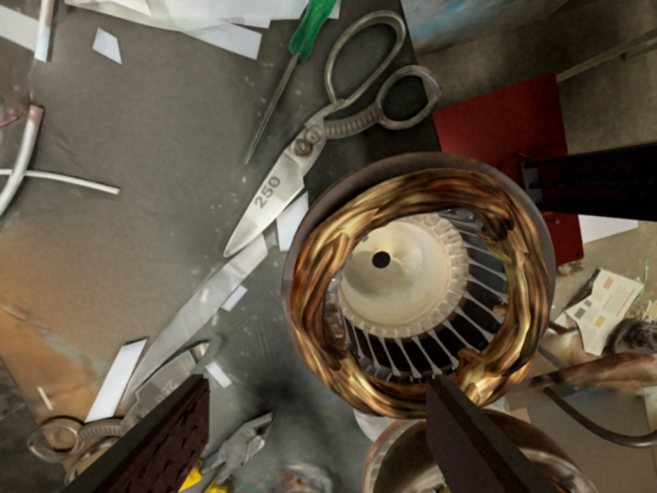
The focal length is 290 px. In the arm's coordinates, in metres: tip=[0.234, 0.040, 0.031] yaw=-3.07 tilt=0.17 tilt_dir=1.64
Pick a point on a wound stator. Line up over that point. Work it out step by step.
Wound stator: pixel (316, 326)
Where the gripper would land: (321, 348)
Error right in the image ≈ -0.002 m
Error up in the image ≈ 0.010 m
Image right, in the arm's axes = (cos(yaw), sin(yaw)) = (cos(-3.07), sin(-3.07)) = (-0.997, -0.072)
Image up, in the arm's axes = (-sin(yaw), cos(yaw)) = (0.072, -0.997)
Move = error right × image right + error up × image up = -0.002 × (-0.997, -0.072) + 0.010 × (0.072, -0.997) = (0.003, -0.010) m
Target = tip + move = (0.234, 0.040) + (0.003, -0.010) = (0.237, 0.030) m
Length of the move = √(0.003² + (-0.010)²) = 0.010 m
Lined up before the move (within 0.02 m)? 0.010 < 0.02, so yes
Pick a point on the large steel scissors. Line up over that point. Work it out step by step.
Large steel scissors: pixel (283, 191)
Where the gripper would land: (321, 348)
Error right in the image ≈ -0.038 m
Error up in the image ≈ 0.064 m
Image right, in the arm's axes = (cos(yaw), sin(yaw)) = (cos(-3.07), sin(-3.07)) = (-0.997, -0.072)
Image up, in the arm's axes = (-sin(yaw), cos(yaw)) = (0.072, -0.997)
Move = error right × image right + error up × image up = -0.038 × (-0.997, -0.072) + 0.064 × (0.072, -0.997) = (0.042, -0.061) m
Target = tip + move = (0.234, 0.040) + (0.042, -0.061) = (0.276, -0.021) m
Length of the move = √(0.042² + (-0.061)²) = 0.074 m
Lined up before the move (within 0.02 m)? 0.074 ≥ 0.02, so no
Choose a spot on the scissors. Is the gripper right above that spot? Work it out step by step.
Scissors: pixel (162, 378)
Where the gripper would land: (321, 348)
Error right in the image ≈ -0.166 m
Error up in the image ≈ -0.122 m
Image right, in the arm's axes = (cos(yaw), sin(yaw)) = (cos(-3.07), sin(-3.07)) = (-0.997, -0.072)
Image up, in the arm's axes = (-sin(yaw), cos(yaw)) = (0.072, -0.997)
Move = error right × image right + error up × image up = -0.166 × (-0.997, -0.072) + (-0.122) × (0.072, -0.997) = (0.157, 0.134) m
Target = tip + move = (0.234, 0.040) + (0.157, 0.134) = (0.391, 0.174) m
Length of the move = √(0.157² + 0.134²) = 0.206 m
Lined up (within 0.02 m)? 0.206 ≥ 0.02, so no
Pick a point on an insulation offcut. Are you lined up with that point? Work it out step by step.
Insulation offcut: pixel (120, 375)
Where the gripper would land: (321, 348)
Error right in the image ≈ -0.213 m
Error up in the image ≈ -0.124 m
Image right, in the arm's axes = (cos(yaw), sin(yaw)) = (cos(-3.07), sin(-3.07)) = (-0.997, -0.072)
Image up, in the arm's axes = (-sin(yaw), cos(yaw)) = (0.072, -0.997)
Move = error right × image right + error up × image up = -0.213 × (-0.997, -0.072) + (-0.124) × (0.072, -0.997) = (0.203, 0.139) m
Target = tip + move = (0.234, 0.040) + (0.203, 0.139) = (0.437, 0.179) m
Length of the move = √(0.203² + 0.139²) = 0.246 m
Lined up (within 0.02 m)? 0.246 ≥ 0.02, so no
